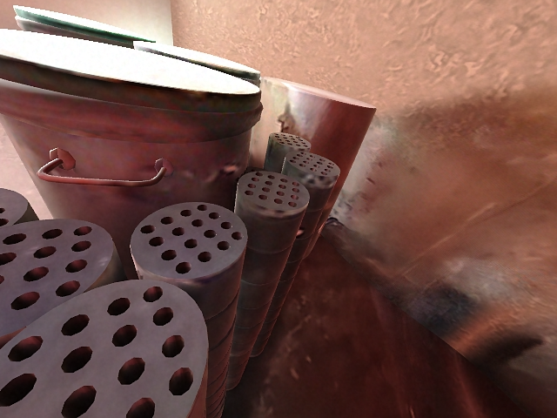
For the perforated cylinder at column 275, row 211 and the surface at column 169, row 214, whose distance to the camera is larger? perforated cylinder at column 275, row 211
Work out how far the surface at column 298, row 163 is from the camera's viewpoint. (Unit: mm) Leave out the unit. 335
The surface at column 126, row 268 or the surface at column 150, row 252: which one is nearer the camera? surface at column 150, row 252
Give me the direct distance from the surface at column 169, row 214 to the perforated cylinder at column 275, row 211. (Unit: mm) Leave out the unit. 111
Give me the direct distance from the surface at column 16, row 64 to the surface at column 126, row 268. (Unit: mm) Leave out the unit. 295
the camera and the surface at column 182, row 150 more than 570mm apart? No.
